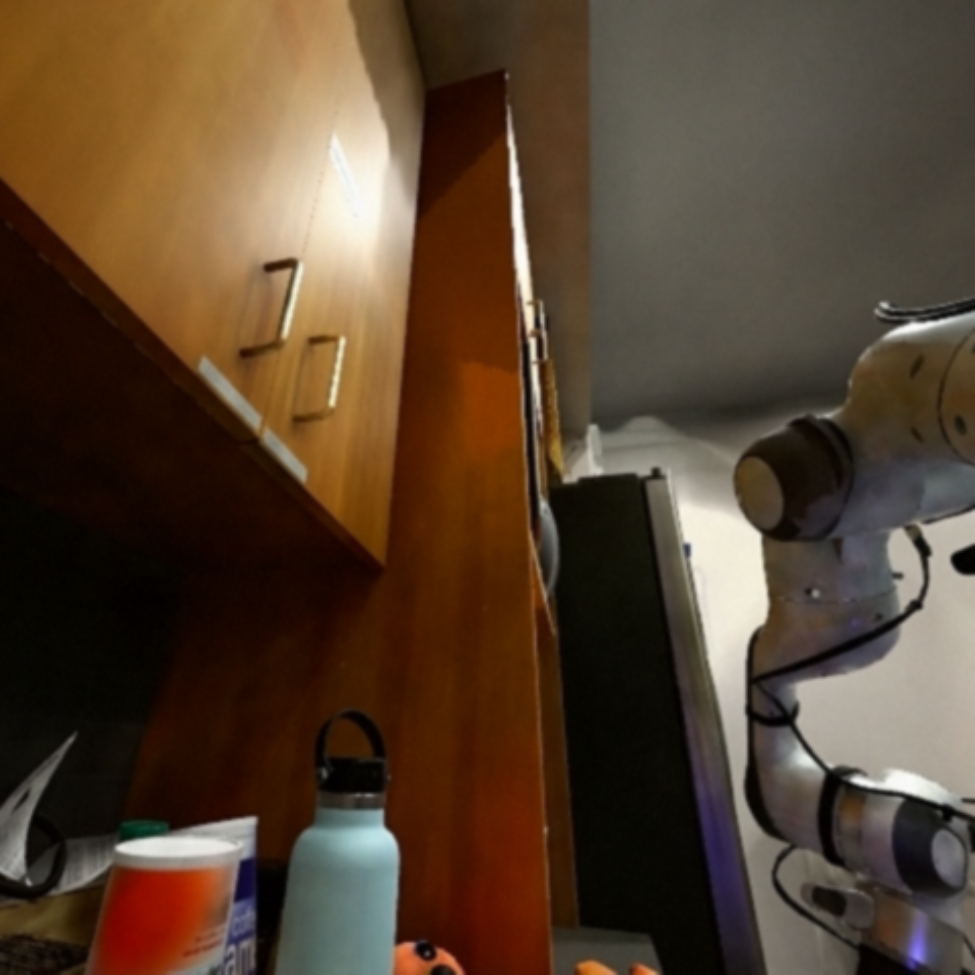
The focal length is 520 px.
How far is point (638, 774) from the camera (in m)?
1.01
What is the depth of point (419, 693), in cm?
58.7
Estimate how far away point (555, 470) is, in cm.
152.5
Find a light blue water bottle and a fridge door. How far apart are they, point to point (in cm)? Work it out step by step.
Light blue water bottle: at (350, 925), depth ≈ 30.7 cm
Fridge door: at (718, 823), depth ≈ 94.6 cm
Gap across the image ≈ 66.7 cm
Depth gap = 94.6 - 30.7 = 63.9 cm
Total distance = sqrt(gap across the image^2 + depth gap^2) = sqrt(66.7^2 + 63.9^2) = 92.4 cm
